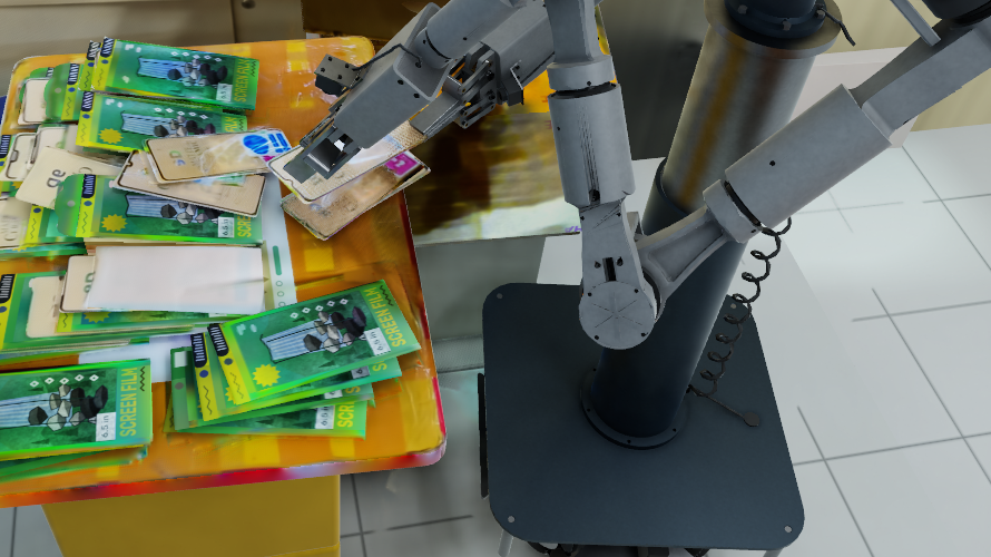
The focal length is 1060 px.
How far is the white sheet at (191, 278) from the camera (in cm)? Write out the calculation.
Real size ≈ 17.2 cm
Opposite edges: (92, 274), (263, 281)
Size in the image = √((263 − 92)² + (281 − 274)²) = 171 px
Distance = focal length × real size ÷ size in the image = 1060 × 17.2 ÷ 171 = 106.6 cm
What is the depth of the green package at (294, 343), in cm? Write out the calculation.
Real size ≈ 18.6 cm
Opposite edges: (221, 366), (401, 312)
Size in the image = √((401 − 221)² + (366 − 312)²) = 188 px
Distance = focal length × real size ÷ size in the image = 1060 × 18.6 ÷ 188 = 104.9 cm
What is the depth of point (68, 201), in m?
1.109
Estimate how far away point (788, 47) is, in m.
1.224
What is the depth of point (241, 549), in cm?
122.7
